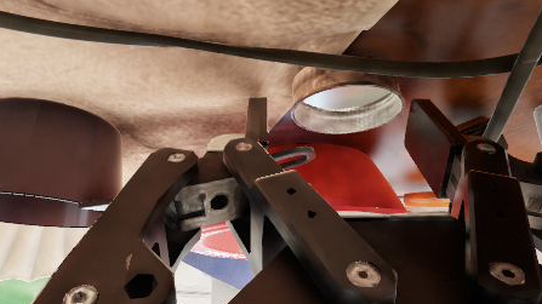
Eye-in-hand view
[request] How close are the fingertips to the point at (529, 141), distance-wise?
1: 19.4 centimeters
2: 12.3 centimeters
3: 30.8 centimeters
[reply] 2
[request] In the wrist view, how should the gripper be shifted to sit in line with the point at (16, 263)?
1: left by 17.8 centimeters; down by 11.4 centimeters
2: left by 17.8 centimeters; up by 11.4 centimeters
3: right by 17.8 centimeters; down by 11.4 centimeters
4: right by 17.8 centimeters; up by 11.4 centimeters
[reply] 1
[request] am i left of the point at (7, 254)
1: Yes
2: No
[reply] 2
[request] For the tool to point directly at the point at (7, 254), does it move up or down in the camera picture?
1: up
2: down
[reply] 2
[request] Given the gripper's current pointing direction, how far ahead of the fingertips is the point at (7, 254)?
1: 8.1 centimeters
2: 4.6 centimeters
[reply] 2
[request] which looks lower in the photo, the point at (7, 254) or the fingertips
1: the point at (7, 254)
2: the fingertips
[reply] 1
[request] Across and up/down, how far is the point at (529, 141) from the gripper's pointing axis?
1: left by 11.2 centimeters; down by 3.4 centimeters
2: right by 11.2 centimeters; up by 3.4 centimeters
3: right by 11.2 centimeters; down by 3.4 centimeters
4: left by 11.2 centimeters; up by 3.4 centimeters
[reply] 3
